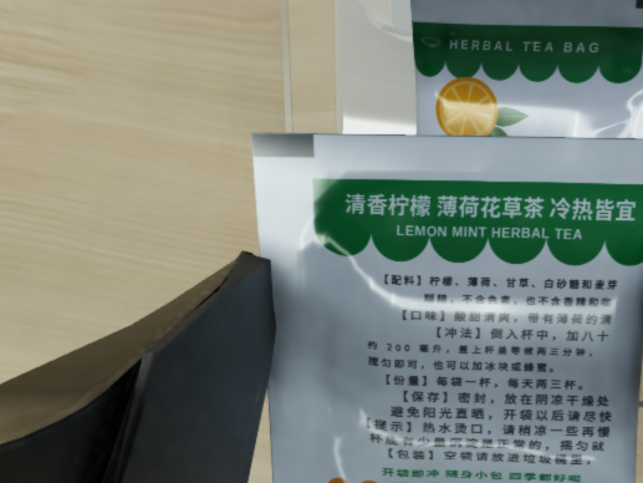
closer one (the sachet at (475, 332), the point at (11, 274)): sachet at (475, 332)
d(the sachet at (475, 332), the point at (343, 301)) (mm): 23
distance from the point at (210, 442) to the point at (503, 197) (mm): 59
depth at the point at (616, 194) (mm): 134
which nearer the point at (210, 442) or the point at (374, 397): point at (210, 442)
